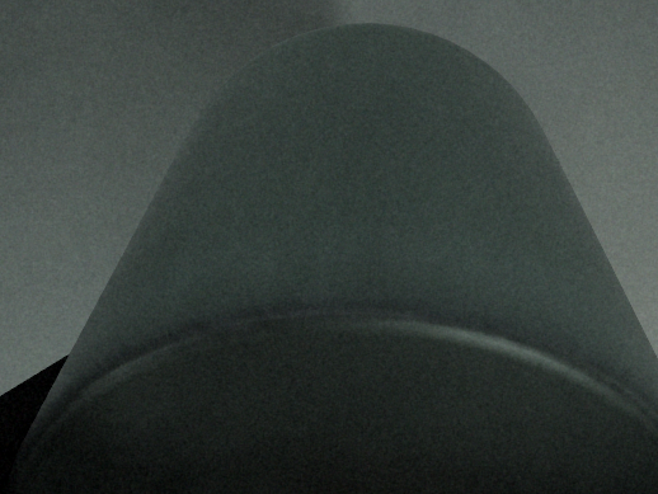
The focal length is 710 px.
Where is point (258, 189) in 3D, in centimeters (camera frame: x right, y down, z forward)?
(-0.7, -0.6, 7.2)

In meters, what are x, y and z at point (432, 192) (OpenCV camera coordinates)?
(0.010, -0.005, 0.069)

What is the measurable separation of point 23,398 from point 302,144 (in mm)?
45

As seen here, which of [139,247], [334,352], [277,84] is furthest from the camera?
[277,84]

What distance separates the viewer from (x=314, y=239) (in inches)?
2.42

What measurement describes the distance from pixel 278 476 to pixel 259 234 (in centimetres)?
2.2

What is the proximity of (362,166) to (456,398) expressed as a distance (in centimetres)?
2.7

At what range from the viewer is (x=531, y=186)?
0.081 metres

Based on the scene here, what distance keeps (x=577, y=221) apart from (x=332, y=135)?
1.19 inches

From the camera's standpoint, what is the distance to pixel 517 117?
103mm

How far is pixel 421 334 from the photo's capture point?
2.10 inches

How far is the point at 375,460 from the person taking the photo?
6.1 centimetres

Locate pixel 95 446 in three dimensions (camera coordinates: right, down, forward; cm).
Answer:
(-2.0, 1.7, 6.2)

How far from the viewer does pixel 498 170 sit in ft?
0.259

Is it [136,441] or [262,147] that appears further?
[262,147]

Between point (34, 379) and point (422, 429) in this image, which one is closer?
point (422, 429)

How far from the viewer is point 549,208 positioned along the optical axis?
0.078 meters

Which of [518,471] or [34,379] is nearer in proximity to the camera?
[518,471]

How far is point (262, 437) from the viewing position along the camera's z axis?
60 mm

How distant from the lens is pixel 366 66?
100mm

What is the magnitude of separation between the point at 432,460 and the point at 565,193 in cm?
4.4

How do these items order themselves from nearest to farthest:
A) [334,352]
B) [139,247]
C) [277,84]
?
[334,352], [139,247], [277,84]
